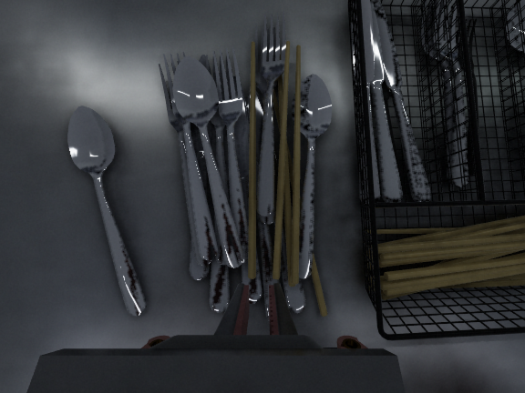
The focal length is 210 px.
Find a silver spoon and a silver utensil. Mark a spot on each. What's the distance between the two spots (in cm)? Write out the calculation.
Silver spoon: at (92, 160), depth ≈ 19.1 cm
Silver utensil: at (217, 274), depth ≈ 18.6 cm
Gap in the image plane ≈ 15.5 cm
Depth gap = 19.1 - 18.6 = 0.5 cm
Distance = sqrt(gap in the image plane^2 + depth gap^2) = sqrt(15.5^2 + 0.5^2) = 15.5 cm
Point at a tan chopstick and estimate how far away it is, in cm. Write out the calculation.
Pixel: (252, 253)
Edges: (252, 42), (252, 279)
Size in the image = 279 - 42 = 237 px
Real size ≈ 22.0 cm
Depth = focal length * real size / size in the image = 210 * 22.0 / 237 = 19.5 cm
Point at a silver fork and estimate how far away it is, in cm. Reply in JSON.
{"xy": [268, 69], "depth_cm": 20.0}
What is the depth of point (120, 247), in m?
0.180
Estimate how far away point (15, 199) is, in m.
0.190
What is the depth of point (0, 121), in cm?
19.4
